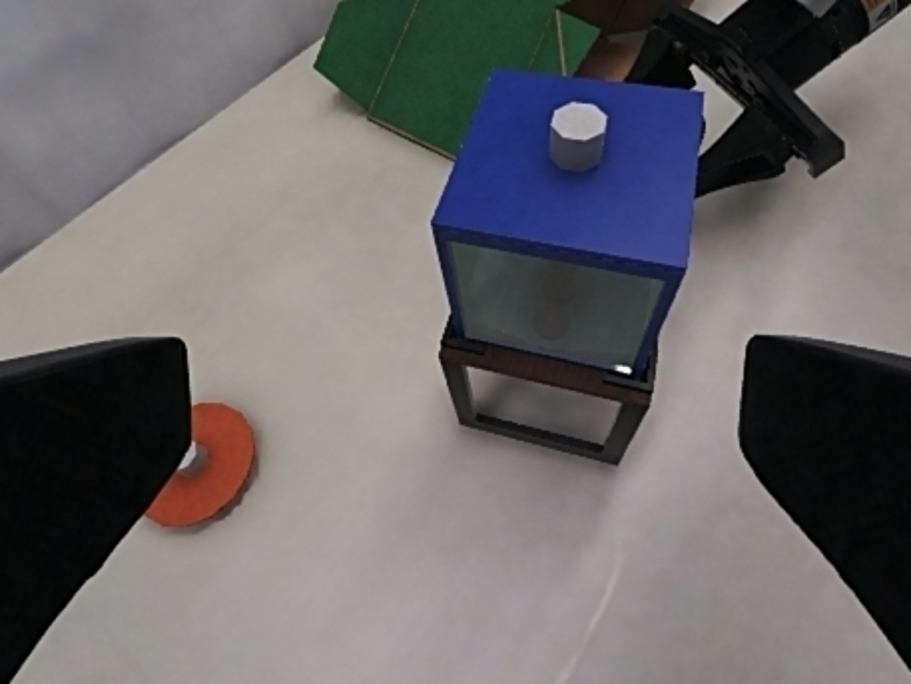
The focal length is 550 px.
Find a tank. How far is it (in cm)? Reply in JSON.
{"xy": [595, 324], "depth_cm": 21.3}
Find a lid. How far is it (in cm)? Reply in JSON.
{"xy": [547, 182], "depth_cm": 19.3}
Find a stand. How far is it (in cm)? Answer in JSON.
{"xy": [612, 387], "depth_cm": 24.0}
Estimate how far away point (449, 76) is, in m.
0.46
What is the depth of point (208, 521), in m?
0.32
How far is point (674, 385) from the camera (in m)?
0.34
